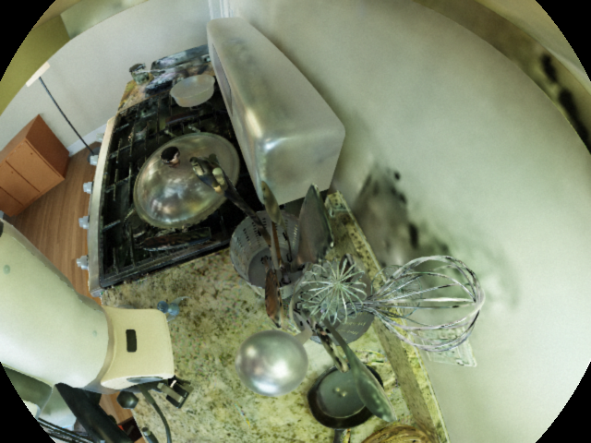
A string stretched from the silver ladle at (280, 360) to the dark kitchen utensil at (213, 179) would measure 23.4 cm.
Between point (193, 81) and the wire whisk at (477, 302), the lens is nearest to the wire whisk at (477, 302).
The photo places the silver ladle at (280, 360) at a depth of 20.3 cm.
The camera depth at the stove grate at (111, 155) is 57.6 cm.
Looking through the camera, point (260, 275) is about 47.6 cm away.
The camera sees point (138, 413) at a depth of 30.0 cm.
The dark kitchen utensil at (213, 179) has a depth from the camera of 28.2 cm.
